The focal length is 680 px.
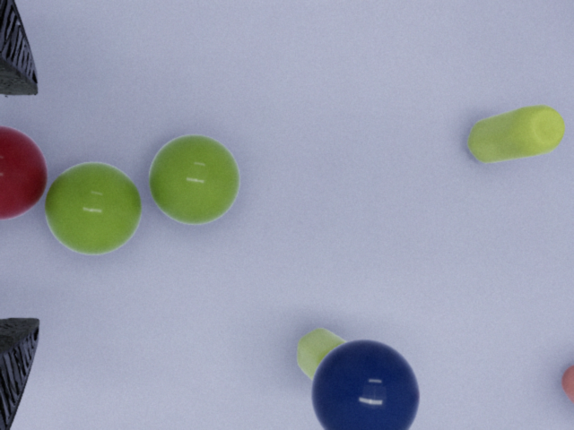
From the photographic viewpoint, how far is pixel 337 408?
20.4 cm

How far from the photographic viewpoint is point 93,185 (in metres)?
0.24

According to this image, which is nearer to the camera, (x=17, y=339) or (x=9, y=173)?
(x=17, y=339)

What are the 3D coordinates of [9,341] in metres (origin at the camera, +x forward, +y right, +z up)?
(0.159, -0.065, -0.030)

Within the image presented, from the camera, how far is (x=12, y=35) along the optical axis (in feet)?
0.53

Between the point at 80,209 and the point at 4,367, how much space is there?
8.9cm

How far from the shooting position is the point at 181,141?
0.25 meters

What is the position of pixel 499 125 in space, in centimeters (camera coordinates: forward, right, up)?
(26.9, 8.4, 3.5)

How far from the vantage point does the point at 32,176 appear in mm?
239

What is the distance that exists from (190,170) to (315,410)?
94 millimetres

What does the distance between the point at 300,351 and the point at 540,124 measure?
12.6 cm

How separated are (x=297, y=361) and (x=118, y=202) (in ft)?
0.32

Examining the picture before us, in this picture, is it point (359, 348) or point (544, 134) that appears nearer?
point (359, 348)

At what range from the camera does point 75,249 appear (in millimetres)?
245

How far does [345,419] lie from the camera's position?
0.666ft

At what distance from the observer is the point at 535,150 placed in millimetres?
254

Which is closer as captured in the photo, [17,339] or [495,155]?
[17,339]
